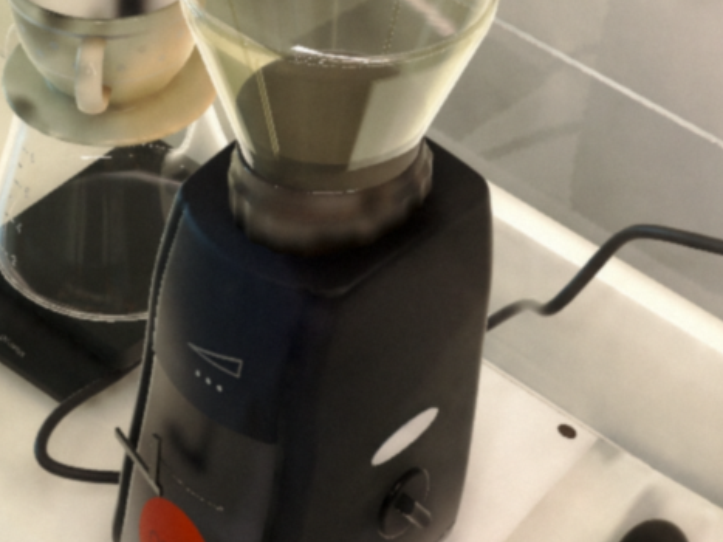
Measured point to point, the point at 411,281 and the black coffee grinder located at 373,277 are 2.6 centimetres apart.
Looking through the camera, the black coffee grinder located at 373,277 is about 90.8 centimetres away.
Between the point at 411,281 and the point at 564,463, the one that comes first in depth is the point at 411,281.
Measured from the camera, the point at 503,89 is 109.7 centimetres away.
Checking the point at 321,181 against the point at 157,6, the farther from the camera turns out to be the point at 157,6.
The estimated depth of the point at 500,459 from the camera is 114.1 centimetres.
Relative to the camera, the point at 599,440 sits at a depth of 114.5 centimetres.
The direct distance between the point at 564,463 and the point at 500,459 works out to 3.3 centimetres.
